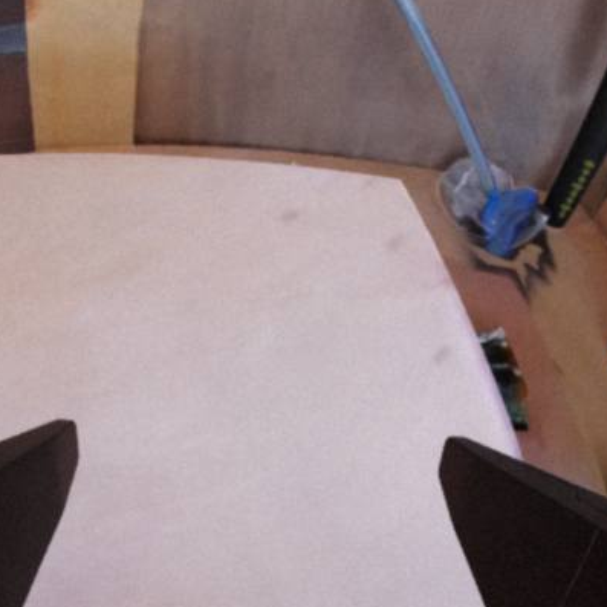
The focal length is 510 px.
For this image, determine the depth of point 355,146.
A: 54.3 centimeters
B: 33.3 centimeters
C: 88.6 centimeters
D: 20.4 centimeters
C
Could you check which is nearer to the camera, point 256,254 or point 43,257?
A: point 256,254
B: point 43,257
B
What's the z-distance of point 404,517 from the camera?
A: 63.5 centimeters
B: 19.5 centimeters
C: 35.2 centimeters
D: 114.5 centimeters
B
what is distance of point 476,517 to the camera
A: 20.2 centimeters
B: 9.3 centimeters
B
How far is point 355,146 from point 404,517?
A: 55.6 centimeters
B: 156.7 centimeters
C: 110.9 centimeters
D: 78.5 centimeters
D
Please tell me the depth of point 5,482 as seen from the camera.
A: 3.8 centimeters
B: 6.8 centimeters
B
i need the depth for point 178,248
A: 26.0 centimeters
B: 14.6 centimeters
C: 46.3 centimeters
A
